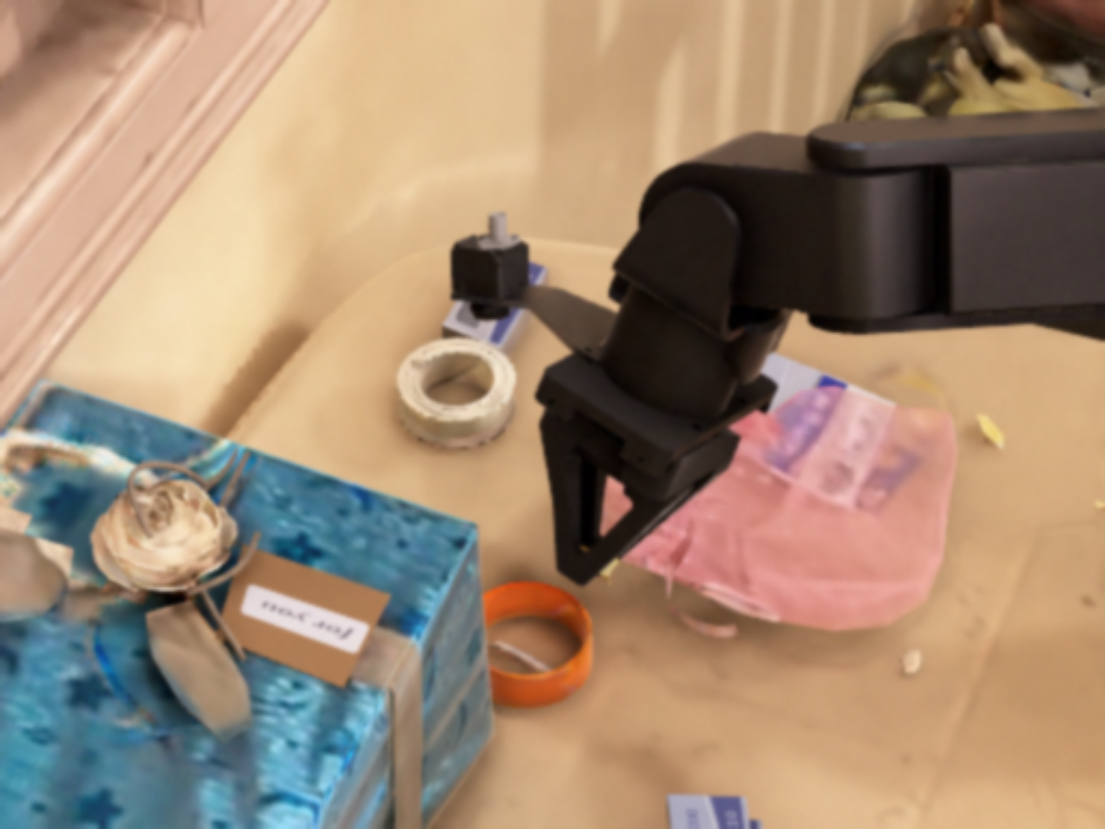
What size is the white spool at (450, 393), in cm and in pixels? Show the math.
Actual span ≈ 5.2 cm
Endpoints: (399, 393), (513, 393)
Span in pixels = 513 − 399 = 114 px
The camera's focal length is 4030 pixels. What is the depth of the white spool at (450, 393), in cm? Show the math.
Depth = focal length × actual span / span in pixels = 4030 × 5.2 / 114 = 183.8 cm
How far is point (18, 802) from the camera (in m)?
1.524
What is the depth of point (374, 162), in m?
1.997
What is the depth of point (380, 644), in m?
1.576
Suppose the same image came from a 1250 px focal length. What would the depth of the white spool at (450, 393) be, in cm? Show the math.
Depth = focal length × actual span / span in pixels = 1250 × 5.2 / 114 = 57.0 cm
